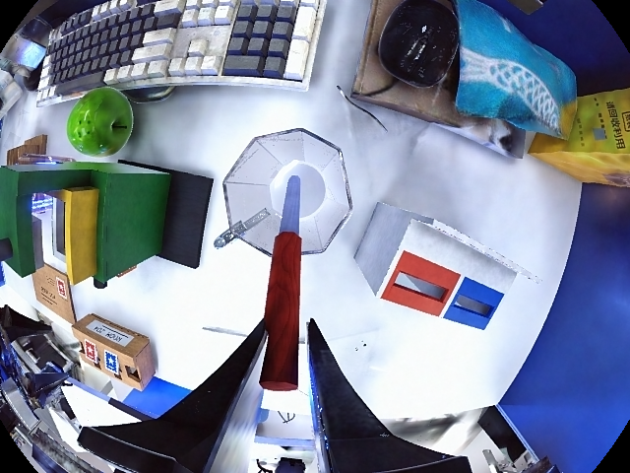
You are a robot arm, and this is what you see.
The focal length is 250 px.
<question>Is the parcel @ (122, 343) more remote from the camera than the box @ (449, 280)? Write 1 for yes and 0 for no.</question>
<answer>1</answer>
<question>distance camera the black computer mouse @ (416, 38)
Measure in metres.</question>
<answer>0.160 metres</answer>
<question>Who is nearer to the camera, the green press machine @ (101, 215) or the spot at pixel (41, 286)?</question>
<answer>the green press machine @ (101, 215)</answer>
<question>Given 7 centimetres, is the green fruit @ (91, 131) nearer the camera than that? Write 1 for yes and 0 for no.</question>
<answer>0</answer>
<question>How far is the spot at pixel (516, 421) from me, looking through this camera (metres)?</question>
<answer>0.270 metres</answer>
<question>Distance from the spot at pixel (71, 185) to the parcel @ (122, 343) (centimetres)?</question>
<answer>24.3 centimetres</answer>
